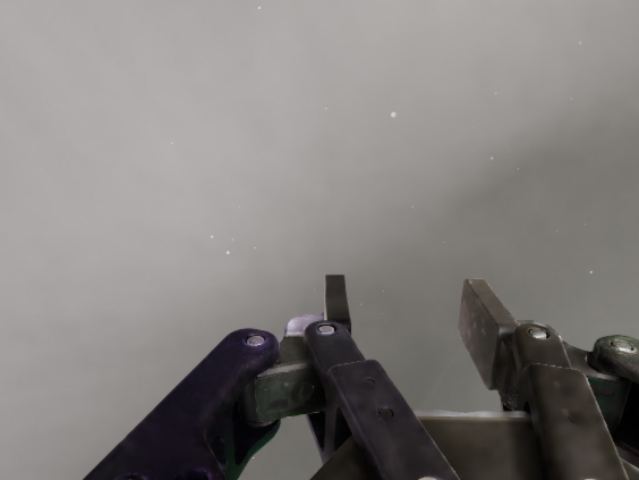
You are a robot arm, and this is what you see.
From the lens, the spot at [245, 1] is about 22.9 cm away.
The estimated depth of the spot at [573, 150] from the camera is 24.8 cm.
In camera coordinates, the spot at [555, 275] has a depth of 26.9 cm.
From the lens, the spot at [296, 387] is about 11.6 cm away.
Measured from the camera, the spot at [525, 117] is 24.3 cm away.
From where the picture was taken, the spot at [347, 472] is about 7.9 cm away.
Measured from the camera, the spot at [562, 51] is 23.4 cm away.
